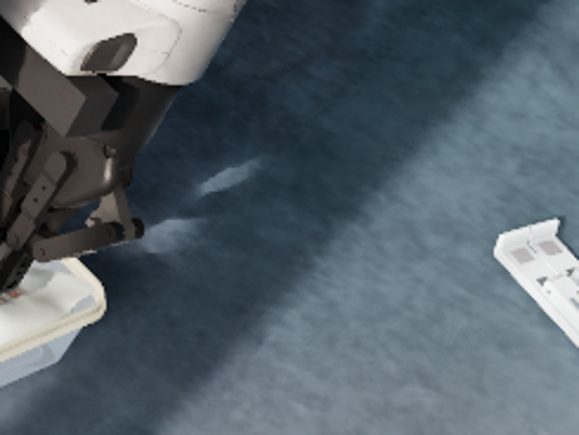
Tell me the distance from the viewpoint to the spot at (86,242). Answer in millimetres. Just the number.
1208

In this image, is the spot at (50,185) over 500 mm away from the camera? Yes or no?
yes

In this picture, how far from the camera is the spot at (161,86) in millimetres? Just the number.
1175

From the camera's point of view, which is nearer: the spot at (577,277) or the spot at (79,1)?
spot at (79,1)

